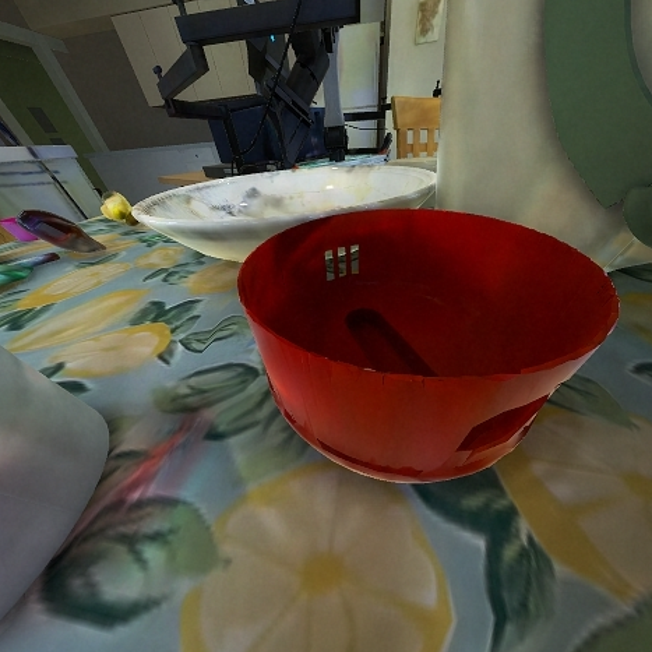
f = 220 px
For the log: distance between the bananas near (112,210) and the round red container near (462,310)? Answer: ~57.7 centimeters
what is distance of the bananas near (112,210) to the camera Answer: ~40.5 centimeters
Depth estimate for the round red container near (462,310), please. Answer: ~12.5 centimeters
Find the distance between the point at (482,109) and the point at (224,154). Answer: ~122.8 centimeters
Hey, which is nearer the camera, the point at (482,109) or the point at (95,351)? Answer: the point at (482,109)
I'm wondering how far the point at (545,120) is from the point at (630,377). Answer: ~14.0 centimeters
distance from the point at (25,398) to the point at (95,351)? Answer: ~10.0 centimeters
